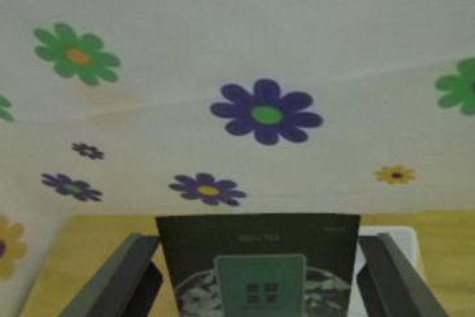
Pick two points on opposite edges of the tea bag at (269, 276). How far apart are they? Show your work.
Real size ≈ 7.9 cm
Edges: (170, 279), (353, 274)
Size in the image = √((353 - 170)² + (279 - 274)²) = 183 px
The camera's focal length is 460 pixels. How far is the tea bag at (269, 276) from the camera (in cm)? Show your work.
Distance from the camera = focal length · real size / size in the image = 460 · 7.9 / 183 = 19.9 cm
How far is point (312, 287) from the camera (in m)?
0.20
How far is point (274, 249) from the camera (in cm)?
18.5
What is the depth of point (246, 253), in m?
0.19
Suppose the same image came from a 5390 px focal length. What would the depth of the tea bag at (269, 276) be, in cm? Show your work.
Distance from the camera = focal length · real size / size in the image = 5390 · 7.9 / 183 = 232.7 cm
